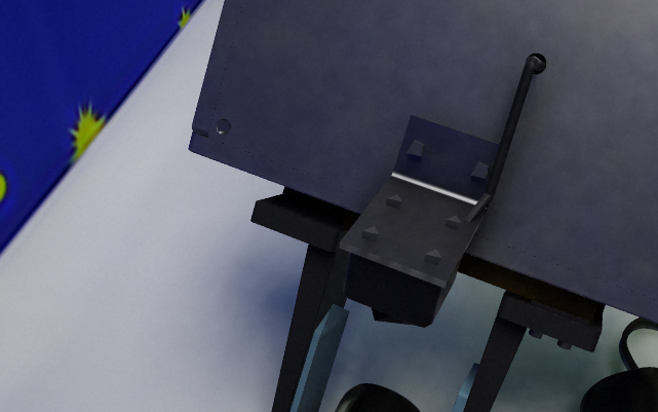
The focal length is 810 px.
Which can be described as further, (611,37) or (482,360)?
(482,360)

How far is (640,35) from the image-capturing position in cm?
19.4

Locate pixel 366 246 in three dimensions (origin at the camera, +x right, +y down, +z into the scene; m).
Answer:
(0.009, 0.009, 0.191)

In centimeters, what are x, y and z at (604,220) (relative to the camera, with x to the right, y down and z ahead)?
(7.0, 0.4, 20.2)

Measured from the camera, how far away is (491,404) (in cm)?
22.4

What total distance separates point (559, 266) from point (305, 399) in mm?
91

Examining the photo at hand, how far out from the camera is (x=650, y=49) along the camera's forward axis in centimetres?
19.3

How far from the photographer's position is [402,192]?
0.211 m

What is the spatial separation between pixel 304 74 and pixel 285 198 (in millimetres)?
43

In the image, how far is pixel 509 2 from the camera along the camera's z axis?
20.3 cm

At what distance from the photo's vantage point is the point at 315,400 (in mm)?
265

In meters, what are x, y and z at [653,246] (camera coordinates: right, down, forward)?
(0.082, 0.010, 0.199)

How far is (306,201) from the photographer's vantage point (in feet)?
0.811

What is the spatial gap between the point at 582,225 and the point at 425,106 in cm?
5.1

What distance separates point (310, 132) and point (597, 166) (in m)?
0.078

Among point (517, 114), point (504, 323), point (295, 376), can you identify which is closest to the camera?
point (517, 114)

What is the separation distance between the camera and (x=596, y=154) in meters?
0.201

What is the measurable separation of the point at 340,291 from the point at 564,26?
10.7 centimetres

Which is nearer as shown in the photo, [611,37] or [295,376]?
[611,37]

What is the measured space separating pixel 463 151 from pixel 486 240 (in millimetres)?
25

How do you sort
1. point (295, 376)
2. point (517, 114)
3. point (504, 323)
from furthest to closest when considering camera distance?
1. point (295, 376)
2. point (504, 323)
3. point (517, 114)

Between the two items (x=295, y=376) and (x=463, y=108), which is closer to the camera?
(x=463, y=108)

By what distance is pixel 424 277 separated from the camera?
185mm
